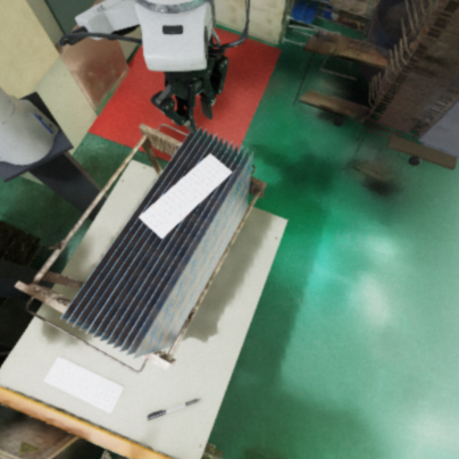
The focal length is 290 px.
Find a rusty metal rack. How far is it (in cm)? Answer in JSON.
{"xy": [57, 303], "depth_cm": 69.5}
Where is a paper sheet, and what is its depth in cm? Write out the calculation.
Position in the image: (163, 218)
Opposite edges: (150, 228), (220, 161)
Span in pixels = sqrt((220 - 150)**2 + (228 - 161)**2) = 97 px
True span ~ 21.4 cm
Depth = focal length * true span / span in pixels = 290 * 21.4 / 97 = 64.0 cm
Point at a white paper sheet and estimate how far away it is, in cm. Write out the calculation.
Position in the image: (61, 373)
Opposite edges: (51, 368), (116, 400)
Span in pixels = sqrt((116 - 51)**2 + (400 - 368)**2) = 72 px
True span ~ 20.9 cm
Depth = focal length * true span / span in pixels = 290 * 20.9 / 72 = 84.2 cm
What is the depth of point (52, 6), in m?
1.487
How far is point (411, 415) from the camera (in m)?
1.613
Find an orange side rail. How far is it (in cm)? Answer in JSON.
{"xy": [40, 414], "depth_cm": 79.3}
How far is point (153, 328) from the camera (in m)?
0.577
